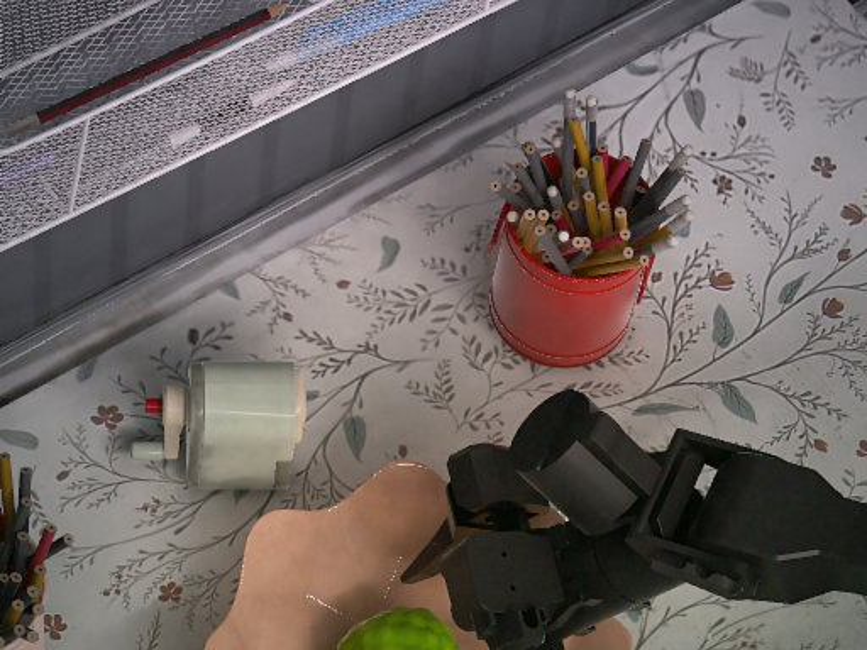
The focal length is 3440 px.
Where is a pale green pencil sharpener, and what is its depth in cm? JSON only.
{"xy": [246, 440], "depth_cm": 208.1}
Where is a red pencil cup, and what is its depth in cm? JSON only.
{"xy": [522, 308], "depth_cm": 215.9}
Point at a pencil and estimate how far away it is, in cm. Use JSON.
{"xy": [41, 549], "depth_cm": 194.1}
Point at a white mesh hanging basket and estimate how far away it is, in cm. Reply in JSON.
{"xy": [483, 11], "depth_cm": 190.6}
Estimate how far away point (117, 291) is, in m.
2.217
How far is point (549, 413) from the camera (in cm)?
190.2
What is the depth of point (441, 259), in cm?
223.3
